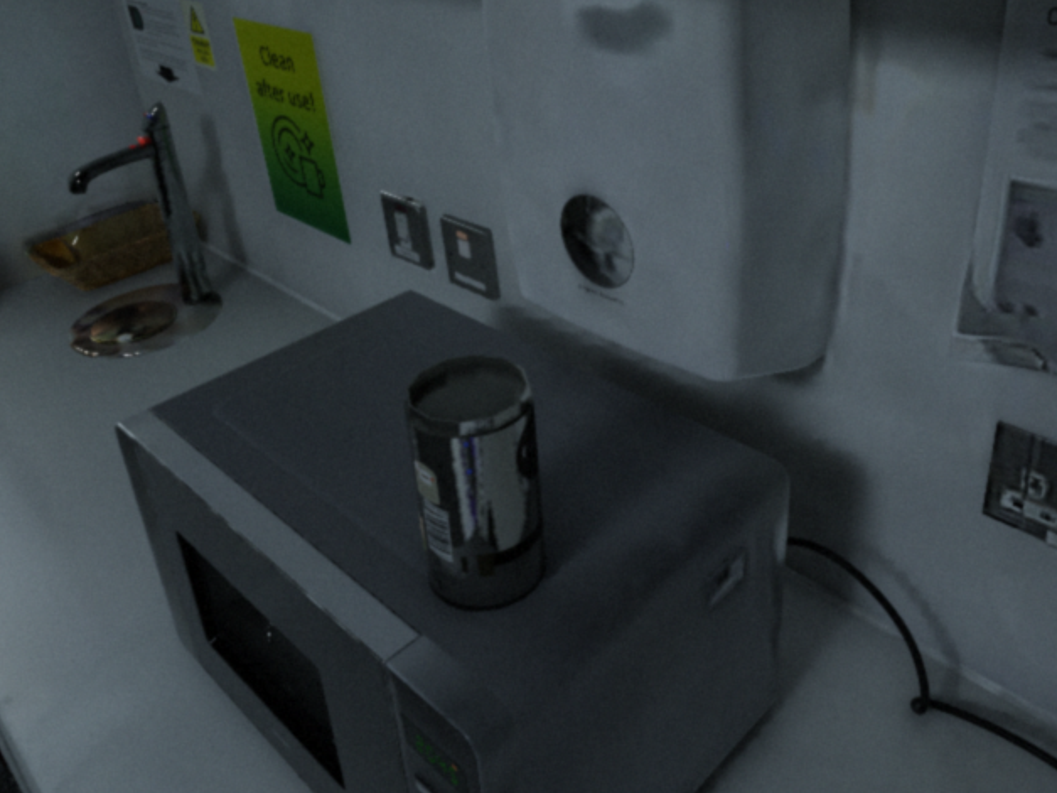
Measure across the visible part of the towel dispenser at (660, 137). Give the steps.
Real span ≈ 26.5 cm
Opposite edges: (495, 133), (845, 142)
Apparent span = √((845 − 495)² + (142 − 133)²) = 350 px
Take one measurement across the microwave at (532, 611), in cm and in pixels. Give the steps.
Real span ≈ 47.0 cm
Opposite edges: (294, 342), (692, 792)
Apparent span = √((692 − 294)² + (792 − 342)²) = 601 px
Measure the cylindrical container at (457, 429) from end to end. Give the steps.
Real span ≈ 14.7 cm
Opposite edges: (465, 356), (485, 610)
Apparent span = √((485 − 465)² + (610 − 356)²) = 255 px
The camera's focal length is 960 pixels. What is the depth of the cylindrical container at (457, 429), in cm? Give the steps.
Distance from the camera = focal length × real span / apparent span = 960 × 14.7 / 255 = 55.3 cm
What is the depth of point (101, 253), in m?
1.542
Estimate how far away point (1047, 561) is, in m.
0.700
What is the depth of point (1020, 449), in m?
0.680
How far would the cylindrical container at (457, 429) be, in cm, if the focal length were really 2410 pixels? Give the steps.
Distance from the camera = focal length × real span / apparent span = 2410 × 14.7 / 255 = 138.9 cm
